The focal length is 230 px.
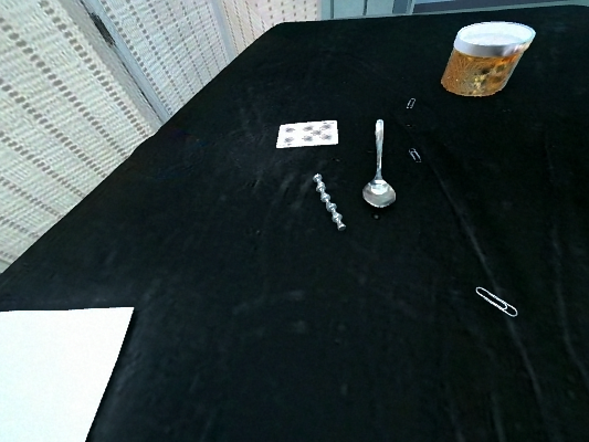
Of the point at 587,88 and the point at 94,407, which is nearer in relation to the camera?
the point at 94,407

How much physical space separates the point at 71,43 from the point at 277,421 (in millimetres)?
644

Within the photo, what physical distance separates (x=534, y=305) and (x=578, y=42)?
1.656 feet

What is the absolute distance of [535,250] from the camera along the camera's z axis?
193 millimetres

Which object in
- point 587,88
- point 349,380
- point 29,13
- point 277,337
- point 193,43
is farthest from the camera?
point 193,43

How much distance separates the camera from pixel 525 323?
16.4 centimetres

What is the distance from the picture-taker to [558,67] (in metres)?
0.343

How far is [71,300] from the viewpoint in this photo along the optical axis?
22.4cm

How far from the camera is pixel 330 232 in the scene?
22.9cm

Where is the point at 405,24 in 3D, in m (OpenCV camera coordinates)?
(0.254, -0.454, 0.524)

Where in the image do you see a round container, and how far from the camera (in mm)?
(474, 43), 291 mm

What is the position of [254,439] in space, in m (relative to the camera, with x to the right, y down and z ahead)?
(-0.026, 0.142, 0.147)

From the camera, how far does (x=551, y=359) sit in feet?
0.495

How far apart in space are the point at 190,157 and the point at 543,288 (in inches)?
16.13

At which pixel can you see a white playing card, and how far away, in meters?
(304, 134), 0.328 meters

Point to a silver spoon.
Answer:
[374,190]

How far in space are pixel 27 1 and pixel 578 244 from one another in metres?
0.766

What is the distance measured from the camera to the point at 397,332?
17.2 cm

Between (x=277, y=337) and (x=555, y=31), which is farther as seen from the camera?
(x=555, y=31)

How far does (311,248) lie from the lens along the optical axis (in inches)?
8.74
